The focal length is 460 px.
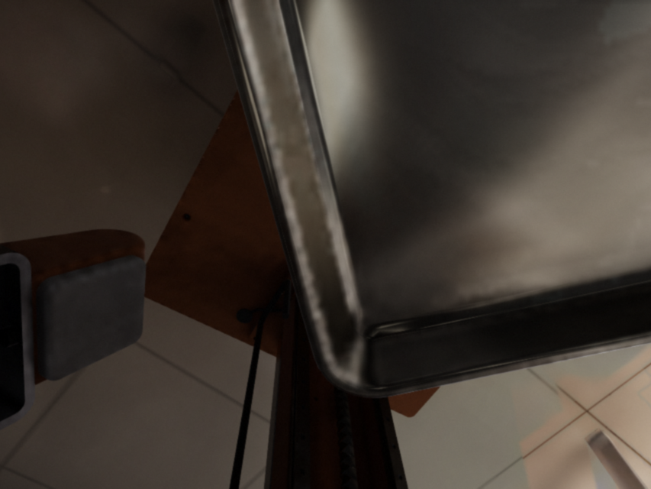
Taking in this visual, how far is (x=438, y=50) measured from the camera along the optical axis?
0.582 ft

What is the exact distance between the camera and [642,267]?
221mm

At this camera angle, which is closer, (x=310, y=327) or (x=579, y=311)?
(x=310, y=327)

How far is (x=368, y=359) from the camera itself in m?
0.221

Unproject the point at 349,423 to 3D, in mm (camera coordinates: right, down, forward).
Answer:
(28, 205, 520)

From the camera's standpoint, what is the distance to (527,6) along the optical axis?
6.77 inches

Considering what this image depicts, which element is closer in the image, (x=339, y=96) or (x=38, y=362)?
(x=38, y=362)

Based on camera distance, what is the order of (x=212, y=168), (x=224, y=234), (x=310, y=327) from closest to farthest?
(x=310, y=327) → (x=212, y=168) → (x=224, y=234)

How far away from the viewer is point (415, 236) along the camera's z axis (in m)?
0.210

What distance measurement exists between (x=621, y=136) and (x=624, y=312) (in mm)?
83

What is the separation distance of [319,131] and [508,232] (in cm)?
10.0

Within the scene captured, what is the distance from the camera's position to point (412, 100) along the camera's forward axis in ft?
0.607

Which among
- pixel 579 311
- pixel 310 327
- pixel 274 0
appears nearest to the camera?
pixel 274 0

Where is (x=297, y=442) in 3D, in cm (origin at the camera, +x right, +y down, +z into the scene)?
(-2.7, 19.2, 44.4)

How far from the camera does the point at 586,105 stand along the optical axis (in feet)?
0.617

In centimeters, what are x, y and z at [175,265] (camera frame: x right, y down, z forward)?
(-24.2, 3.4, 74.5)

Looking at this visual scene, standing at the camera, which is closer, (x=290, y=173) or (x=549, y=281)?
(x=290, y=173)

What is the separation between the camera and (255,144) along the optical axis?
166mm

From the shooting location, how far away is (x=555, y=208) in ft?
0.679

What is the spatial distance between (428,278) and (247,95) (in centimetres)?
12.0

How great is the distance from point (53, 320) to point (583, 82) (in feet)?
0.662

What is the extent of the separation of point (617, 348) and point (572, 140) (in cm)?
9.9
